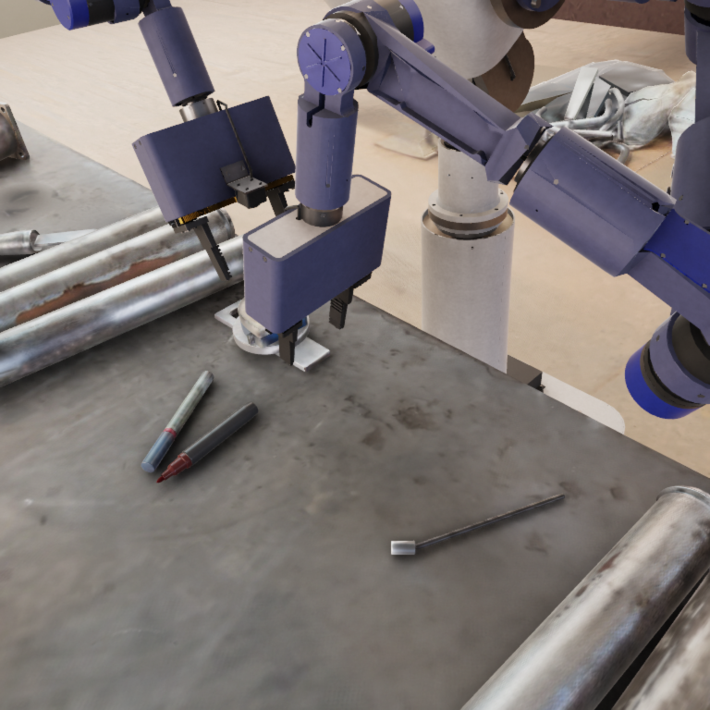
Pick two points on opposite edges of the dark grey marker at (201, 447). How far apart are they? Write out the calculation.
Physical size ≈ 12.0 cm
Edges: (156, 482), (256, 405)
Apparent size = √((256 − 156)² + (482 − 405)²) = 126 px
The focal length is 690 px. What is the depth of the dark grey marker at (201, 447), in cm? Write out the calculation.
Distance from the camera = focal length × physical size / apparent size = 690 × 12.0 / 126 = 65.7 cm
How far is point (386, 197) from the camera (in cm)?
62.3
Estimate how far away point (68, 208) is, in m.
1.113
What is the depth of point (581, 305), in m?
2.340
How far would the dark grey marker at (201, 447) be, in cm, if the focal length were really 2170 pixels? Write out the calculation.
Distance from the camera = focal length × physical size / apparent size = 2170 × 12.0 / 126 = 206.7 cm
